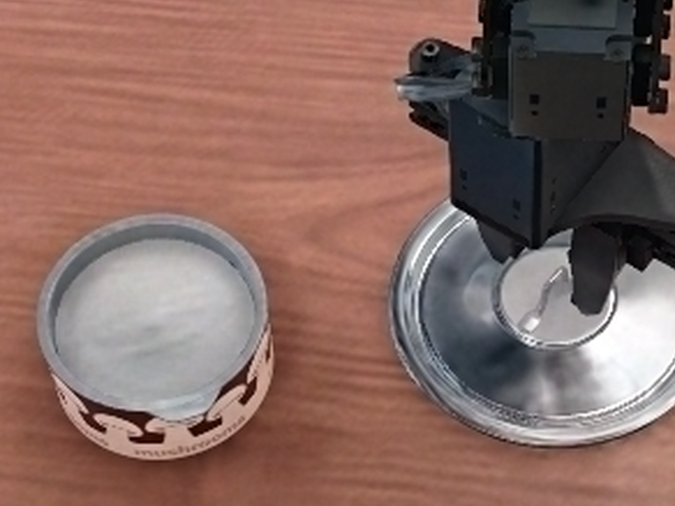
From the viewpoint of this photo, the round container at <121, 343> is 65.1 centimeters away.
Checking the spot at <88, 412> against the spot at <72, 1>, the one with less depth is the spot at <88, 412>.
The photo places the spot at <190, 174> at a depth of 71.2 centimeters.
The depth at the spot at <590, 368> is 66.0 centimeters.
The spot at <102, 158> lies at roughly 71.8 centimeters from the camera.
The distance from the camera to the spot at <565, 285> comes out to 67.3 centimeters.
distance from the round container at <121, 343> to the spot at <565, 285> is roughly 13.5 centimeters
